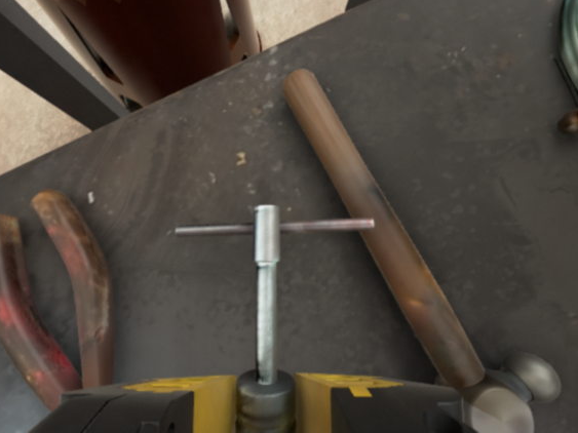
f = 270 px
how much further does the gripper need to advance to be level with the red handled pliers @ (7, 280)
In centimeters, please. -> 4.0 cm
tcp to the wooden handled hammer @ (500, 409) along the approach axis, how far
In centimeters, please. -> 2.3 cm
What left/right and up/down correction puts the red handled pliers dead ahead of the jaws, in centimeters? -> 14.5 cm left; 3.9 cm up
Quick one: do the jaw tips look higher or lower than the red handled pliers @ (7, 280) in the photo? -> lower
